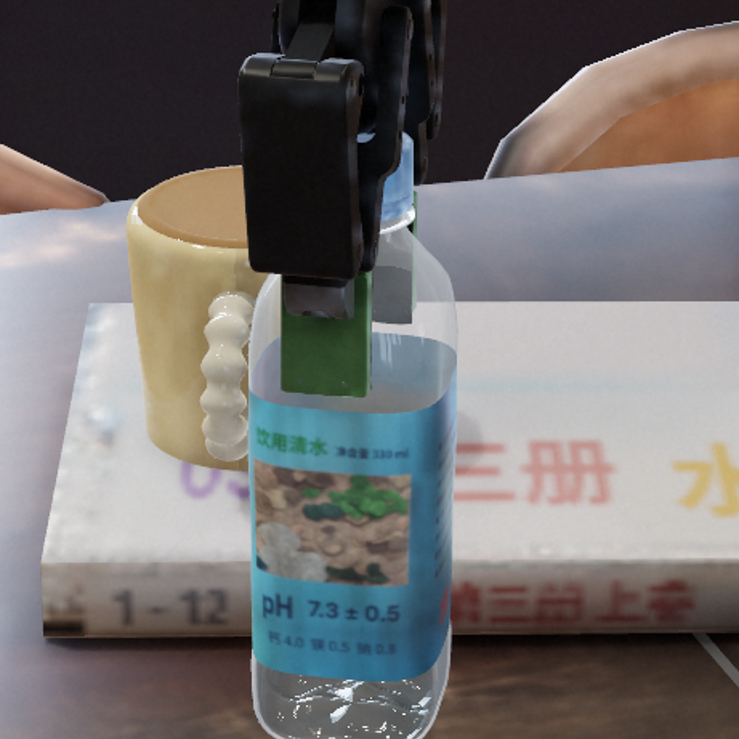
[request] Taking depth into account, what's the distance between the clear water bottle seen at (343, 531) and pixel (459, 345)?
(A) 26.9 centimetres (B) 42.8 centimetres (C) 16.9 centimetres (D) 10.6 centimetres
[reply] B
[request] Guess how far the clear water bottle seen at (343, 531) is from the lens.
(A) 45.8 centimetres (B) 87.6 centimetres (C) 12.5 centimetres (D) 23.9 centimetres
[reply] B
[request] Say whether pixel (302, 520) sits closer to the lens than pixel (654, 547) does.
(A) No (B) Yes
[reply] B
[request] When you look at this photo, can you tell me which of the two, pixel (399, 569) or pixel (459, 345), is positioned farther away from the camera that took it?
(A) pixel (399, 569) (B) pixel (459, 345)
[reply] B
[request] Depth reading at pixel (454, 427)?
(A) 384.1 centimetres (B) 185.4 centimetres (C) 89.5 centimetres (D) 795.9 centimetres
[reply] C
[request] What's the as-the-crow-flies distance from pixel (167, 186) to pixel (454, 427)?
(A) 33.8 centimetres (B) 70.9 centimetres
[reply] A
[request] If I'm looking through this camera, how far away is pixel (593, 412)?
(A) 123.9 centimetres (B) 56.4 centimetres
[reply] A
[request] Depth estimate for pixel (167, 186), please.
(A) 202.8 centimetres (B) 42.8 centimetres (C) 71.9 centimetres (D) 120.7 centimetres
[reply] D
